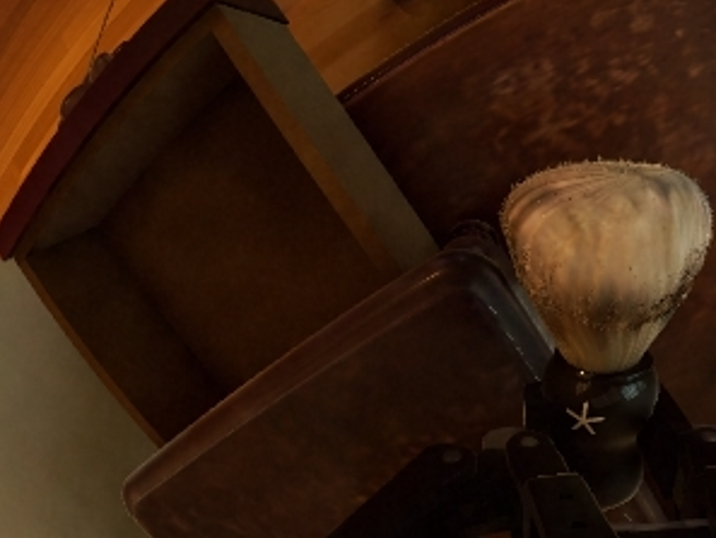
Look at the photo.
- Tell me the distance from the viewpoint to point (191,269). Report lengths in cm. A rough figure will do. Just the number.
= 32
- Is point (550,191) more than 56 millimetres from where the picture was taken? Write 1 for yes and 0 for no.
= 1
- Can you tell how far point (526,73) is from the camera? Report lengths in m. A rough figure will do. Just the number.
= 0.26
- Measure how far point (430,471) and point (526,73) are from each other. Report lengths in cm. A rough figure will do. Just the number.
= 22
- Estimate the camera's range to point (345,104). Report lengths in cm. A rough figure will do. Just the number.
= 29
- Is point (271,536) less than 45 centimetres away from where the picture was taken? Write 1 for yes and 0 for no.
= 1
